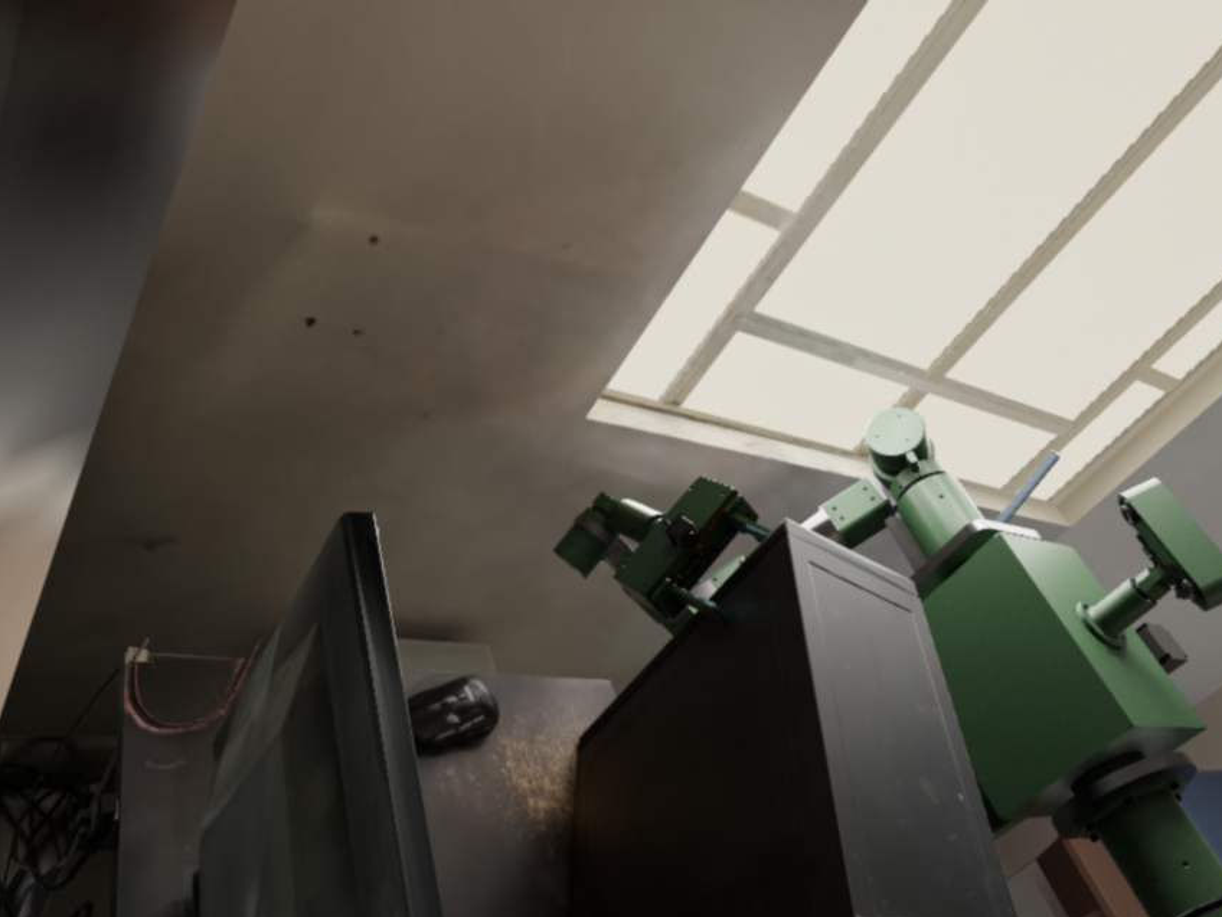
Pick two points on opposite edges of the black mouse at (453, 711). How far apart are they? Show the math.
Actual span ≈ 6.6 cm
Edge pixels: (448, 682), (459, 740)
Apparent span = √((459 - 448)² + (740 - 682)²) = 59 px
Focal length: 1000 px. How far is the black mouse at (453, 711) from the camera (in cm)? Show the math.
Depth = focal length · actual span / apparent span = 1000 · 6.6 / 59 = 111.9 cm
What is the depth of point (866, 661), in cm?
89.5
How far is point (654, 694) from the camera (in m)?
1.076
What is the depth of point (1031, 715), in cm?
114.7
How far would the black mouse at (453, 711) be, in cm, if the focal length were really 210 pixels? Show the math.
Depth = focal length · actual span / apparent span = 210 · 6.6 / 59 = 23.5 cm
